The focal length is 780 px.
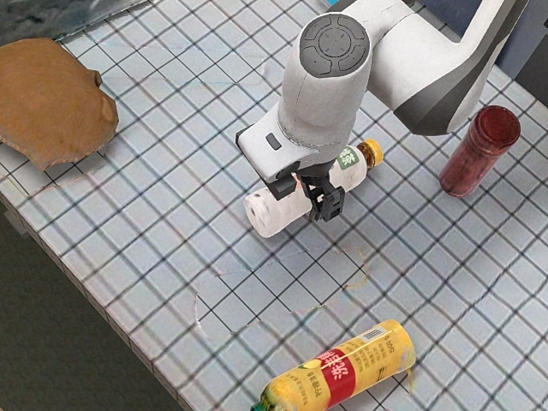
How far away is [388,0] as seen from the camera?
829 millimetres

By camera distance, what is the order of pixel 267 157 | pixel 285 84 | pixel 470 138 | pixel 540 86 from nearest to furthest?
pixel 285 84, pixel 267 157, pixel 470 138, pixel 540 86

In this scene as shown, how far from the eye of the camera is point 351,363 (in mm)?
968

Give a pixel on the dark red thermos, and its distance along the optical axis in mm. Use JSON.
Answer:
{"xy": [458, 172], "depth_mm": 1093}

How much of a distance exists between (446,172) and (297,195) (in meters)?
0.23

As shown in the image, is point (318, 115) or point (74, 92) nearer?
point (318, 115)

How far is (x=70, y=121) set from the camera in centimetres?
105.6

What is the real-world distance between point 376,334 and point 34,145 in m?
0.52

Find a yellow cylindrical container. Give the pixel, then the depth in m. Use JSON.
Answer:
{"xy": [372, 355], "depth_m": 0.974}

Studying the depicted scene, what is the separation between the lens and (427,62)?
0.80m

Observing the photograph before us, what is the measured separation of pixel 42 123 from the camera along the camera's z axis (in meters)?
1.06

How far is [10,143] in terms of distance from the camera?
1.07 metres

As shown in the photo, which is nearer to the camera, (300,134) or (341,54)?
(341,54)

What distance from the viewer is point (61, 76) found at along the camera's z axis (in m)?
1.06

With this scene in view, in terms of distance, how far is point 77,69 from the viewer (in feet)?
3.54

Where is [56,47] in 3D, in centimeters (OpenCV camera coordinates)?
(-30.5, -22.1, 109.6)

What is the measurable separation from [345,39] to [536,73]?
0.73 metres

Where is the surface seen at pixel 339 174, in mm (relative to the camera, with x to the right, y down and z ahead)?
(90, -43, 1079)

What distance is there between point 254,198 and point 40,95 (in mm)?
323
